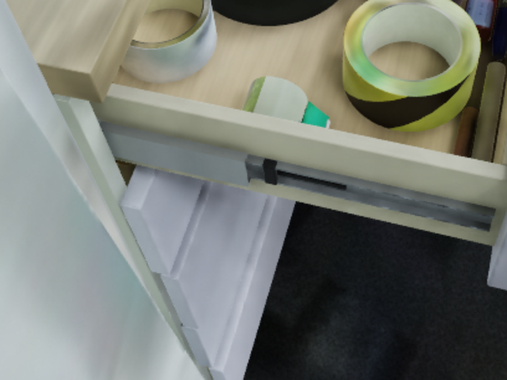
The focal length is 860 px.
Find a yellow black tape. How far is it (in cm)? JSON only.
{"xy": [446, 37], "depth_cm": 70.8}
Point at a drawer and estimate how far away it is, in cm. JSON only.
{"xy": [271, 215], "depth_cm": 116.7}
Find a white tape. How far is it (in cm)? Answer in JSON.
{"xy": [193, 55], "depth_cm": 71.6}
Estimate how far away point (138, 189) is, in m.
0.71
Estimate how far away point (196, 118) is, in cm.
61.7
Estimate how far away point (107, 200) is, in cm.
70.6
